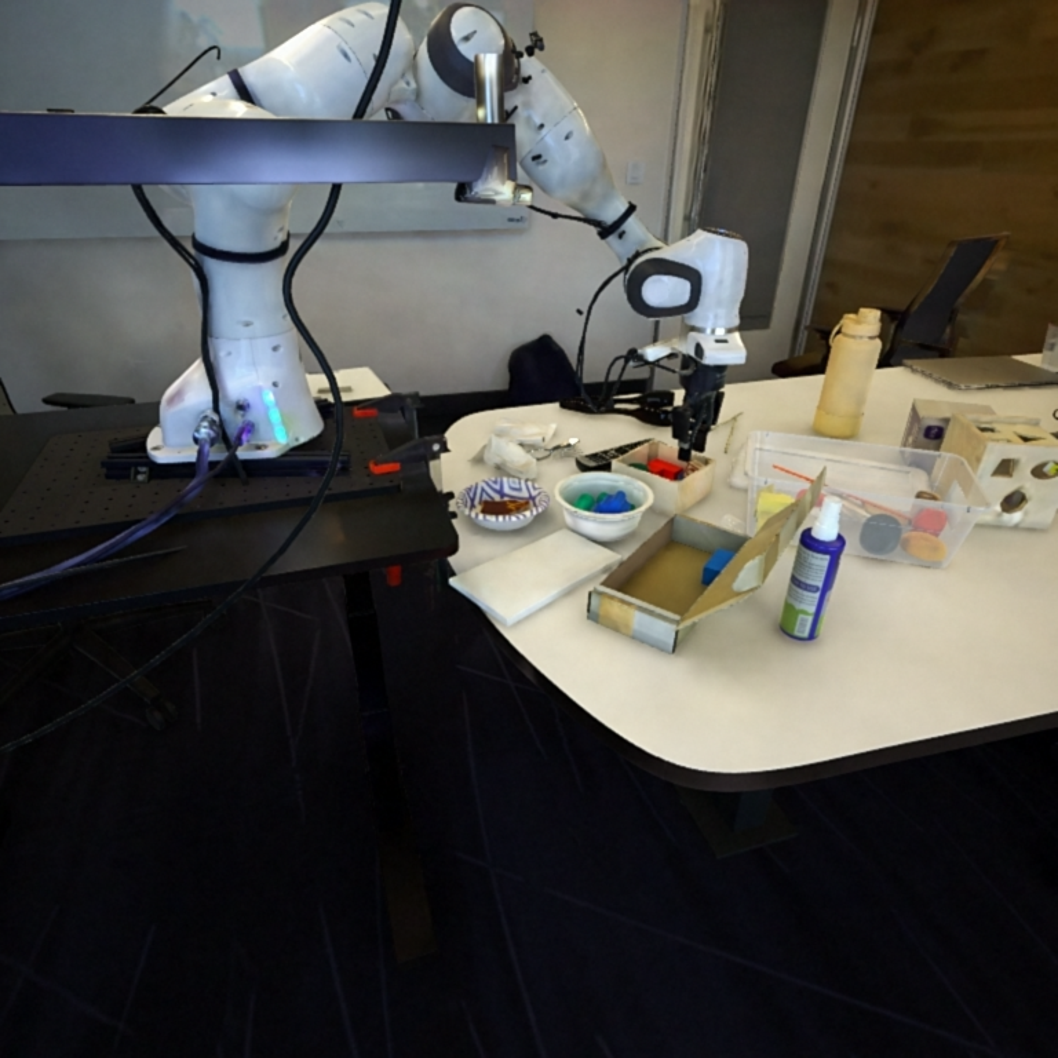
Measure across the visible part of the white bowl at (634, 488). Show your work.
Real size ≈ 12.9 cm
Opposite edges: (563, 506), (648, 506)
Size in pixels = 648 - 563 = 85 px
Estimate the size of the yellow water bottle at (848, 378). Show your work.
Real size ≈ 21.0 cm
Opposite edges: (833, 437), (859, 336)
Size in pixels = √((859 - 833)² + (437 - 336)²) = 104 px
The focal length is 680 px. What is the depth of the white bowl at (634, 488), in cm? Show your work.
Distance from the camera = focal length × real size / size in pixels = 680 × 12.9 / 85 = 103.2 cm
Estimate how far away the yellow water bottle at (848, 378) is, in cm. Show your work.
Distance from the camera = focal length × real size / size in pixels = 680 × 21.0 / 104 = 137.3 cm
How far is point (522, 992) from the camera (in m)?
1.188
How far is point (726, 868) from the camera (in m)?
1.396
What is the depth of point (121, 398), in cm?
175.4
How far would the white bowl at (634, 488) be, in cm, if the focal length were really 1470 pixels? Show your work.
Distance from the camera = focal length × real size / size in pixels = 1470 × 12.9 / 85 = 223.1 cm
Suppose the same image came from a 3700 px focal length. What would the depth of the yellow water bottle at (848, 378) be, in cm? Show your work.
Distance from the camera = focal length × real size / size in pixels = 3700 × 21.0 / 104 = 747.1 cm
